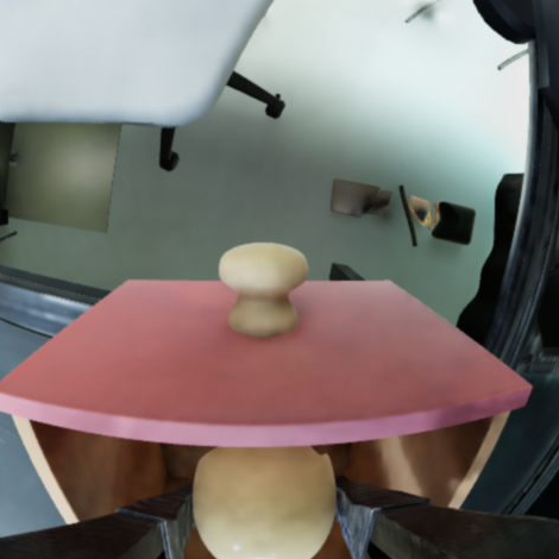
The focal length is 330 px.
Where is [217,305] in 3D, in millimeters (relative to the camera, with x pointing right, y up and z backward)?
(-20, -8, -104)

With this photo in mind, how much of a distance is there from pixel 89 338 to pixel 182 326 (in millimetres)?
26

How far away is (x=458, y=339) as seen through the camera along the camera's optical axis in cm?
7.9

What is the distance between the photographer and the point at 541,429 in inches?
8.09

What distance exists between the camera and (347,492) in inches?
2.95

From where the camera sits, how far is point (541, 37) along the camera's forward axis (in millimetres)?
100

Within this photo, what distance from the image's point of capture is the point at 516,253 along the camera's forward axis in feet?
0.490

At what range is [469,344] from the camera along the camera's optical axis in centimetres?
7.6

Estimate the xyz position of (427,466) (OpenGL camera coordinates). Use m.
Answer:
(0.046, -0.058, -0.083)

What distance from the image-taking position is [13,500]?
0.188 metres

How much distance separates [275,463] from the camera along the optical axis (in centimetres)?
7.1

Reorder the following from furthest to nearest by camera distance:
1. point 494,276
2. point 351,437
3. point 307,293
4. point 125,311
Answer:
point 494,276, point 307,293, point 125,311, point 351,437

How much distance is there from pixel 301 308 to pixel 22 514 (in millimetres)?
362

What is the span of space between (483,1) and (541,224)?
126 mm

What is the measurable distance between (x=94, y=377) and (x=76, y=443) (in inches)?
1.27

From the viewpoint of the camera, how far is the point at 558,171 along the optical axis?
129mm

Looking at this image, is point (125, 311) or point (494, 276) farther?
point (494, 276)

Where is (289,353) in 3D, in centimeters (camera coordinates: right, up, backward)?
(0.2, -1.7, -7.3)

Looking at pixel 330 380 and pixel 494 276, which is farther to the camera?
pixel 494 276

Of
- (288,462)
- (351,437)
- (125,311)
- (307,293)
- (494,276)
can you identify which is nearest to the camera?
(351,437)

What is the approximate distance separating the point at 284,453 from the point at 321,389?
2.8 cm

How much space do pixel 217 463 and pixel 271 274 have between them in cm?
5.1

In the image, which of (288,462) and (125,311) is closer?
(288,462)
